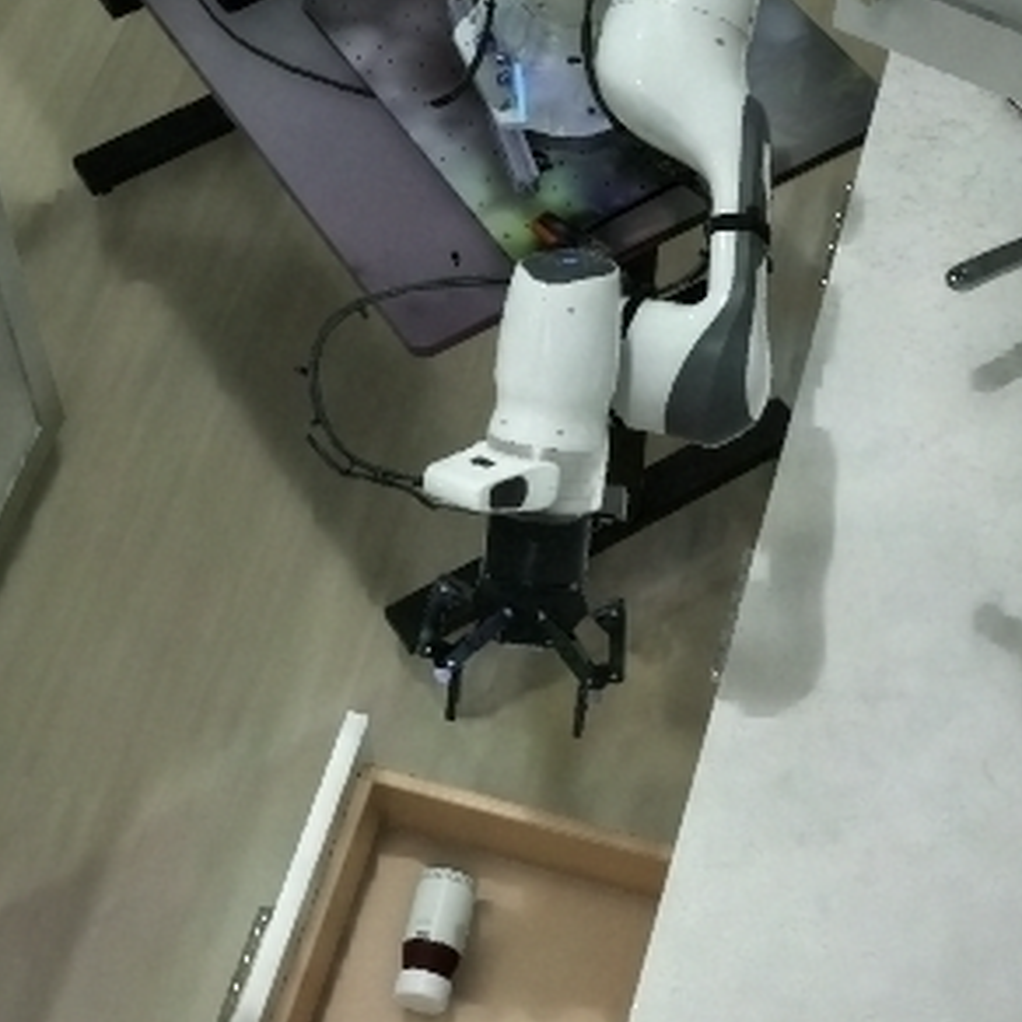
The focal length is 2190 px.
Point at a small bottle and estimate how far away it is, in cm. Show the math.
Position in the image: (439, 918)
Edges: (427, 970), (452, 868)
Size in pixels = sqrt((452 - 427)^2 + (970 - 868)^2) = 105 px
True size: about 8.9 cm
Distance = focal length * true size / size in pixels = 2190 * 8.9 / 105 = 185.6 cm
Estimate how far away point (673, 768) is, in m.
2.771
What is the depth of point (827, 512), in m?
1.848
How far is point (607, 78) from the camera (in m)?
1.640
